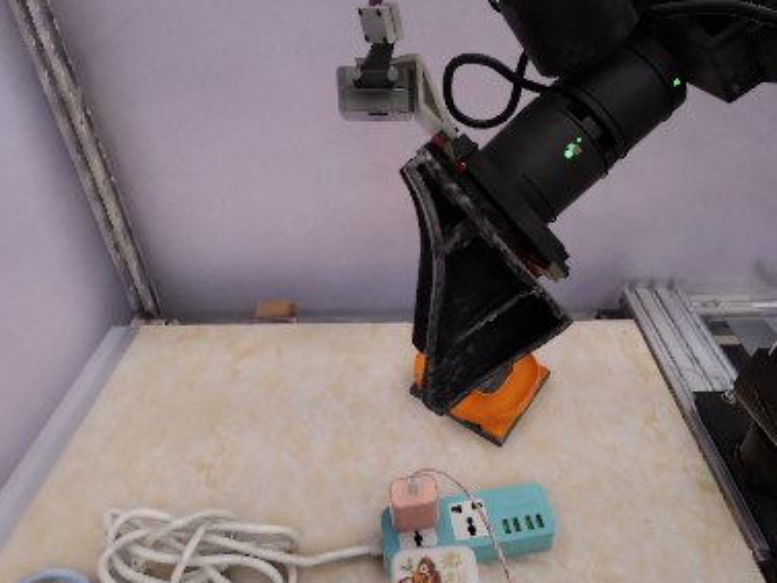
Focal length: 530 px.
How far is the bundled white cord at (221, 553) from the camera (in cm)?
42.6
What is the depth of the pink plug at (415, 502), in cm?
46.5
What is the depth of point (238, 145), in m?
0.678
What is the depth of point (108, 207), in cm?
70.0
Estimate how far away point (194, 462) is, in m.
0.574
